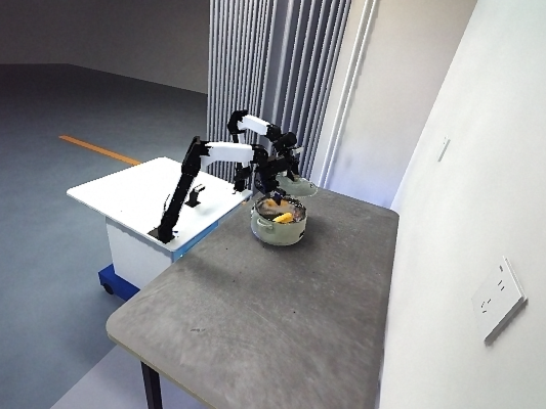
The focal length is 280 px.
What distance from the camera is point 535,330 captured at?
31.4cm

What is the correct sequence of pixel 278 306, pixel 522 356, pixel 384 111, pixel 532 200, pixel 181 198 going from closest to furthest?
pixel 522 356 → pixel 532 200 → pixel 278 306 → pixel 181 198 → pixel 384 111

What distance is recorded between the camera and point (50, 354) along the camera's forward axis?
1365 millimetres

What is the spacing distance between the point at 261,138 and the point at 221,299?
1923 millimetres

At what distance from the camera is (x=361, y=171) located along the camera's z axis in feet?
7.75

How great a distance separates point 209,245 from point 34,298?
135.7 cm

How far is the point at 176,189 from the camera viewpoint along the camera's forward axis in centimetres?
101.6

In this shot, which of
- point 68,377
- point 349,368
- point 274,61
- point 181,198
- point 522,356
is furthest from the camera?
point 274,61

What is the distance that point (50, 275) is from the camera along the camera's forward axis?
5.833 feet

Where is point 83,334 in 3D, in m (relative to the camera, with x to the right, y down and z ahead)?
(-1.067, 0.732, 1.482)

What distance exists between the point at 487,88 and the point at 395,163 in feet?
4.72

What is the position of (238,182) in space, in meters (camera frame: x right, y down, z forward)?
(-0.206, -0.126, 1.582)

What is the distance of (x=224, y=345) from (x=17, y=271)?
6.109 feet

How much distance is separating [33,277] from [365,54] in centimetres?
273.8

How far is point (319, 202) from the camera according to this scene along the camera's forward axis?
1.64 m

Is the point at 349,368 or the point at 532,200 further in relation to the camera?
the point at 349,368

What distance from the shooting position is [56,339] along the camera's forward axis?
56.34 inches

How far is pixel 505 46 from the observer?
0.81m

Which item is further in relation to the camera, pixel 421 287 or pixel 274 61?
pixel 274 61

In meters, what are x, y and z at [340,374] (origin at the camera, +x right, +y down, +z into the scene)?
(0.182, 0.471, 0.786)

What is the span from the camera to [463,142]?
0.87 m

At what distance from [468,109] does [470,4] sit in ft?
4.13

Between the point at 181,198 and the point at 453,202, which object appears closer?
the point at 453,202
